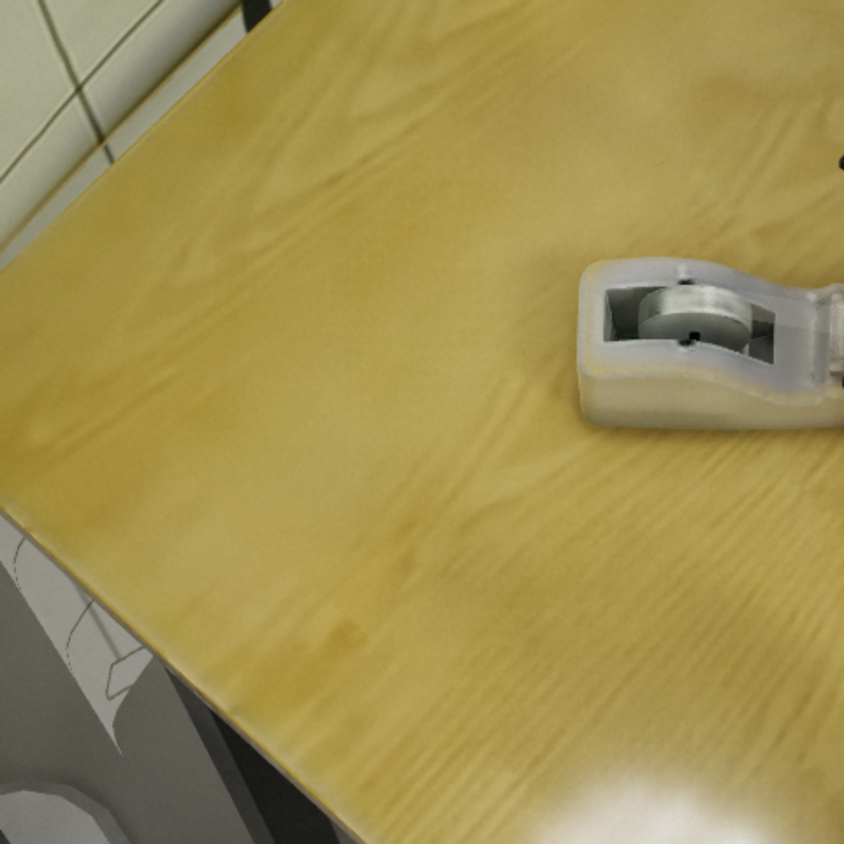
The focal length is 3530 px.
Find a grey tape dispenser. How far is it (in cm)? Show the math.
Position in the image: (630, 333)
Endpoints: (722, 429), (728, 267)
Span in pixels = √((728 - 722)² + (429 - 267)²) = 162 px
Physical span ≈ 6.5 cm
Distance from the camera = focal length × physical span / span in pixels = 3530 × 6.5 / 162 = 141.6 cm
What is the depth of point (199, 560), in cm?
140.4
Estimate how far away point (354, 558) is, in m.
1.400
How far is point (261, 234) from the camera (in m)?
1.460
